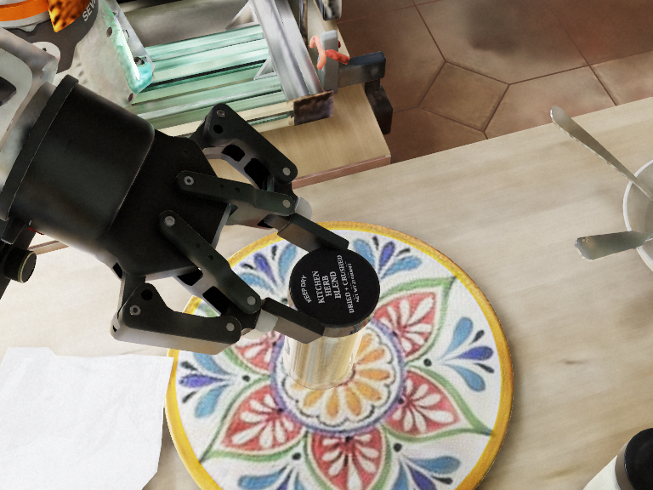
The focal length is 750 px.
Can you measure the surface at (508, 126) to the surface at (265, 3)? I need it in cm. -> That's roughly 120.3 cm.
How far away does the surface at (305, 117) sit from the point where this was shot? I need it in cm. -> About 79.6 cm from the camera.
For this image, determine the depth of the surface at (384, 269). I need it in cm. -> It's roughly 63.1 cm from the lens.
Please estimate how far the surface at (91, 206) lies from the surface at (208, 213). I need it in cm. -> Estimated: 6.4 cm.
